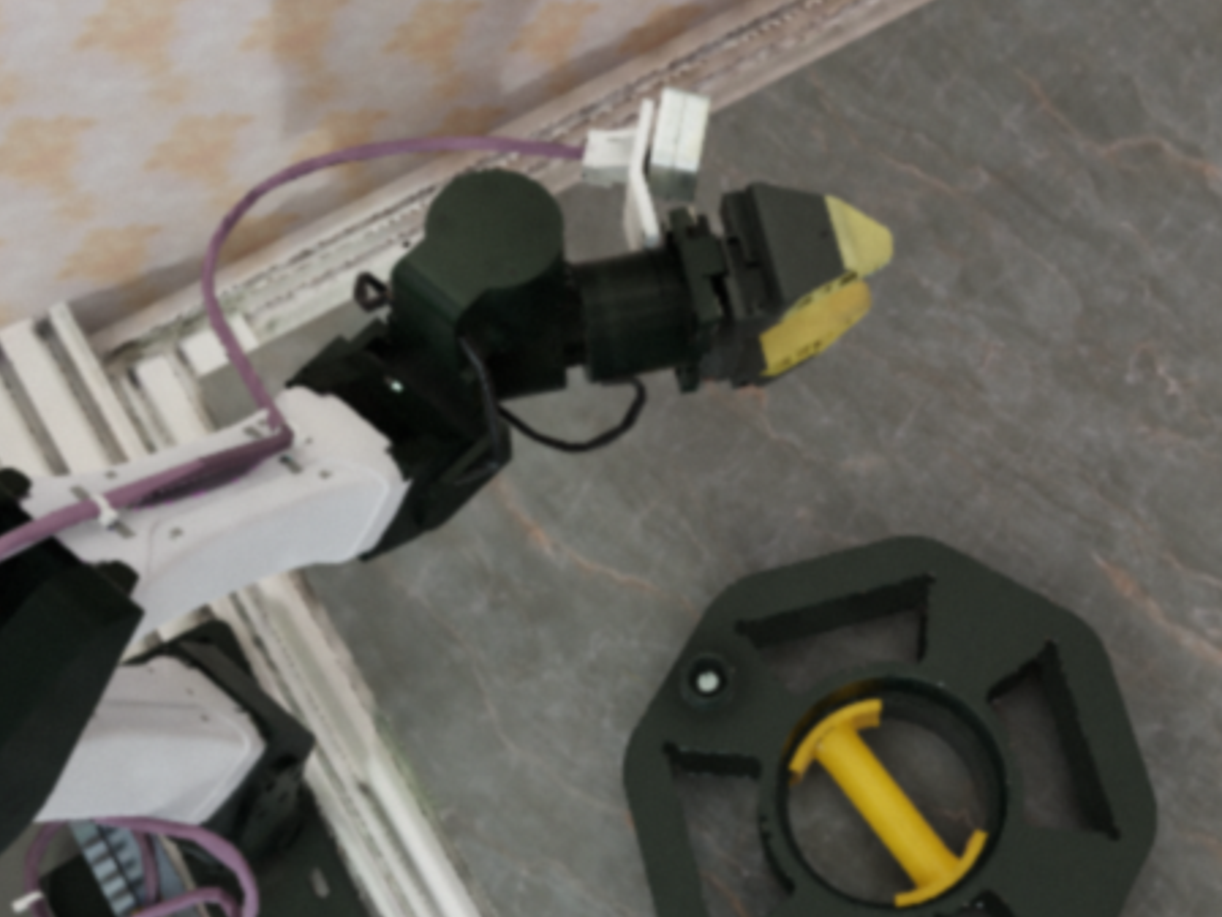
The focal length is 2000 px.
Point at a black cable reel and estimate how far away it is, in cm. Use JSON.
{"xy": [1027, 880], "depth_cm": 100.2}
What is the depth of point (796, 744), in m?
1.05
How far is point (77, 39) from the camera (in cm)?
95.4
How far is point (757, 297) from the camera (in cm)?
89.4
